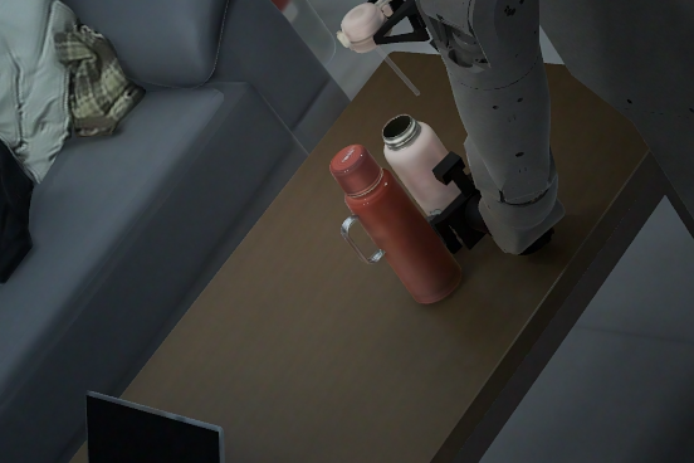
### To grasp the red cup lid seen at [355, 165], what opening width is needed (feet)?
Around 0.2 ft across.

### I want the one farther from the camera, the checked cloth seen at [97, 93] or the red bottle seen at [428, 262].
That would be the checked cloth.

